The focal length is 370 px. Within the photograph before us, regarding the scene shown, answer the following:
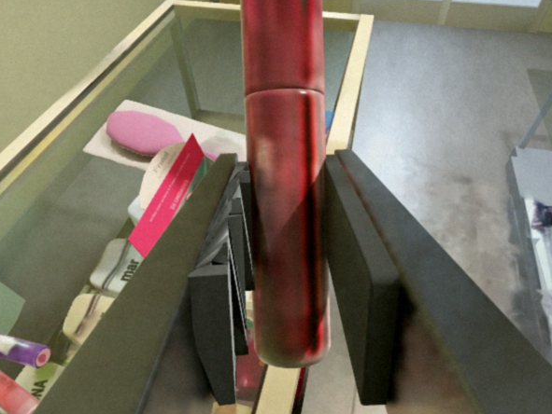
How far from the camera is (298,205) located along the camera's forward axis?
73mm

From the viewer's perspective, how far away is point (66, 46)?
1.57 m

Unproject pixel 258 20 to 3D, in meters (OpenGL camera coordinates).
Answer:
(-0.003, 0.035, -0.071)

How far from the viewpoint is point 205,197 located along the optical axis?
0.06 m

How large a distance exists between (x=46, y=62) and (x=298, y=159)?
1.77 m

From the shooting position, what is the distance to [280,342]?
75 mm

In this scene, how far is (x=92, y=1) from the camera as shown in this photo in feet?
5.47

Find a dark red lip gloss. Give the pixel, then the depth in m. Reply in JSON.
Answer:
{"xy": [305, 302], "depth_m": 0.075}

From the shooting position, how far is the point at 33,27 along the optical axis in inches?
55.40

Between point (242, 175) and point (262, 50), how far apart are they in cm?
2.4

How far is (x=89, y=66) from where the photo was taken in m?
1.72

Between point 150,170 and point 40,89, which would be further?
point 40,89

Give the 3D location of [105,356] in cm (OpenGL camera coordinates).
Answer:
(-1.3, -1.1, -2.9)

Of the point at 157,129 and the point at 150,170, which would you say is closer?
the point at 150,170

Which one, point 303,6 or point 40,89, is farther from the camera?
point 40,89

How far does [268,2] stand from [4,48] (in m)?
1.64

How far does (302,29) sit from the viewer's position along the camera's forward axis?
7.0 cm

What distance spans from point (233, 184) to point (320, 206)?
0.02 meters
